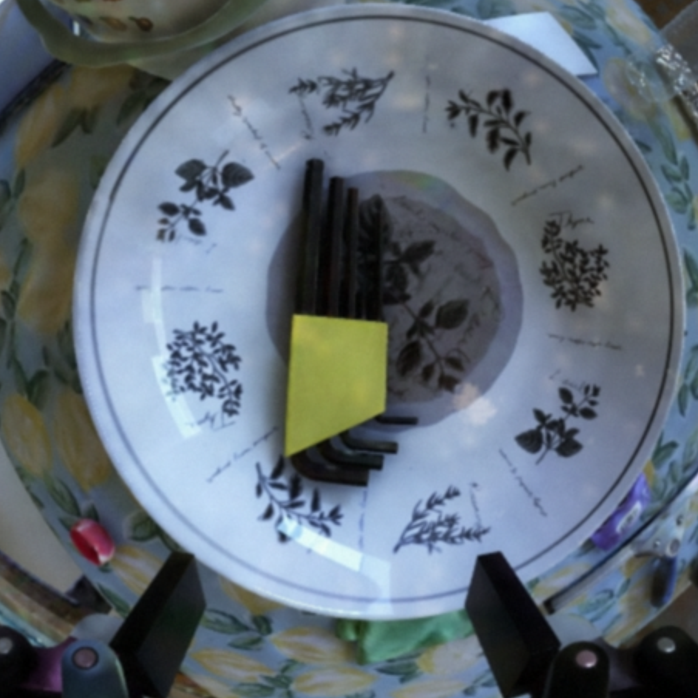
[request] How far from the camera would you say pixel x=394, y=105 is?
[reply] It's about 16.7 cm away.
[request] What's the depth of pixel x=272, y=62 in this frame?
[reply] 13.5 cm or so.
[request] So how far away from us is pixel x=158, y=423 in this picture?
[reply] 16.2 cm, roughly.
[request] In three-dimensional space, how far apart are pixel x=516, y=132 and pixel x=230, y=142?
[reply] They're about 16.5 cm apart.
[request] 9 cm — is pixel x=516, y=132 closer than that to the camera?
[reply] No
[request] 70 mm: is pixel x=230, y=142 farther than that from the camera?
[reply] Yes
